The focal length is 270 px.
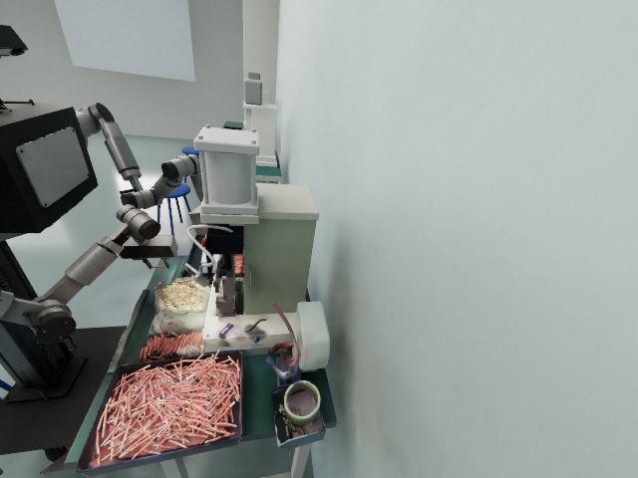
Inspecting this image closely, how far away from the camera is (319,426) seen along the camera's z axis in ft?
2.20

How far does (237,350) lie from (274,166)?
5.847 feet

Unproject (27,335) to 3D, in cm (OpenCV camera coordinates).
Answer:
(-101.7, 33.5, 95.2)

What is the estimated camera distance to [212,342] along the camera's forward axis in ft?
2.60

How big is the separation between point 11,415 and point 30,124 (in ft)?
3.47

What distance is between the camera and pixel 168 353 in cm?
77.5

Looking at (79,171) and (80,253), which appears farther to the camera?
(80,253)

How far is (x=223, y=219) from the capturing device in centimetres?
64.1

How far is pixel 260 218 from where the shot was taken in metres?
0.69

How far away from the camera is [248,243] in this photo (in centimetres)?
72.5

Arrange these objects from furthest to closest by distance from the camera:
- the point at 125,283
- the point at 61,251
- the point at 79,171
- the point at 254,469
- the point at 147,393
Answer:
1. the point at 61,251
2. the point at 125,283
3. the point at 254,469
4. the point at 79,171
5. the point at 147,393

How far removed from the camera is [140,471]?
114.0 cm

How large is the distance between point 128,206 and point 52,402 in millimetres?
906

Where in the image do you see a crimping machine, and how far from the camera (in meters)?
[277,261], 0.776 meters

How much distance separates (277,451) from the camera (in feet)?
4.13

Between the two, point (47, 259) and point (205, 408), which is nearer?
point (205, 408)

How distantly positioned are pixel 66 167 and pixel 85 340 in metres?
0.93

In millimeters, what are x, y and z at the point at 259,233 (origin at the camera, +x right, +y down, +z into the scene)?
(-155, -14, 715)

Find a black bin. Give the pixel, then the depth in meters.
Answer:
[277, 394], 0.721 meters
